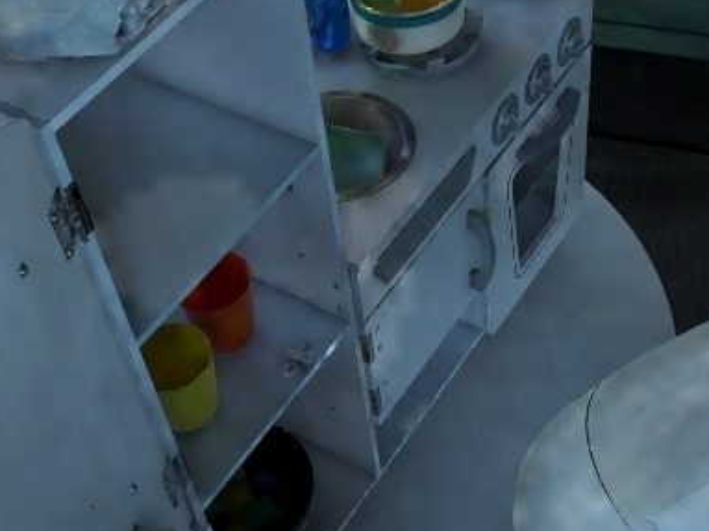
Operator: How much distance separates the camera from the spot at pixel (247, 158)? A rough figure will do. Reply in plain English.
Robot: I'd say 101 centimetres.
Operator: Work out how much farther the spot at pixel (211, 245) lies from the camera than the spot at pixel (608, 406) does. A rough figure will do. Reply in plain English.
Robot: 38 centimetres, approximately.
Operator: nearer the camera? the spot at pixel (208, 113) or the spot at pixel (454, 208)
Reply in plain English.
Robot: The spot at pixel (208, 113), it seems.
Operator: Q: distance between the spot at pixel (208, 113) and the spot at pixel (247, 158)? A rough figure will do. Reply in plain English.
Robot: Approximately 7 centimetres.
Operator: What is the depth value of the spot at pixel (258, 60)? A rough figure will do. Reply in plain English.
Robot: Approximately 97 centimetres.
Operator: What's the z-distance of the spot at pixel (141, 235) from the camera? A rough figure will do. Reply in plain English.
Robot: That's 96 centimetres.
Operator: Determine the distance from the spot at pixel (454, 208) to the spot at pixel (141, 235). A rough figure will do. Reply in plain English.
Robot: Roughly 42 centimetres in a straight line.
